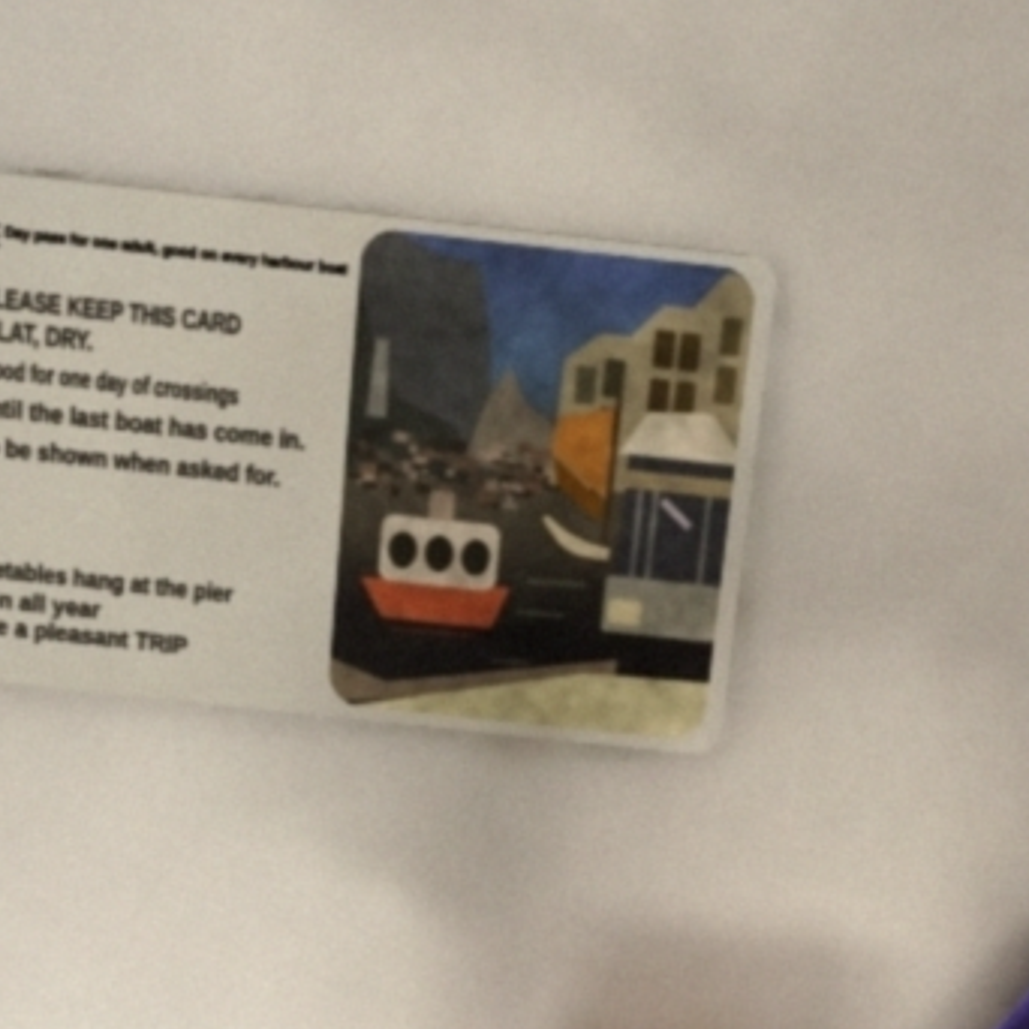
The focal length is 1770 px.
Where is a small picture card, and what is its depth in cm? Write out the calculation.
Location: (239, 485)
Endpoints: (311, 712), (367, 210)
Apparent size = sqrt((367 - 311)^2 + (712 - 210)^2) = 505 px
Physical size ≈ 5.4 cm
Depth = focal length * physical size / apparent size = 1770 * 5.4 / 505 = 18.9 cm
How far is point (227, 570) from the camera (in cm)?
19.1
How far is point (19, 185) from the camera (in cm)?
18.2
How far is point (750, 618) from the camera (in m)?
0.19
